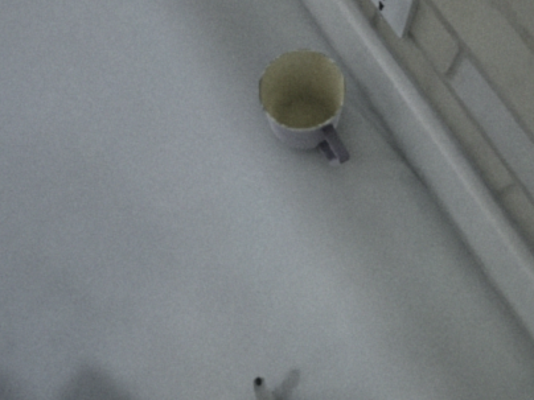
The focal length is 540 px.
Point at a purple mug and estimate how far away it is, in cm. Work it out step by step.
Pixel: (300, 86)
Edge pixels: (300, 49), (305, 147)
Size in pixels = √((305 − 300)² + (147 − 49)²) = 98 px
Physical size ≈ 11.0 cm
Depth = focal length × physical size / size in pixels = 540 × 11.0 / 98 = 60.6 cm
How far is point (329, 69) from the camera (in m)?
0.585
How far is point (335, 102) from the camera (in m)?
0.629
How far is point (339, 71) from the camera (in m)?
0.566
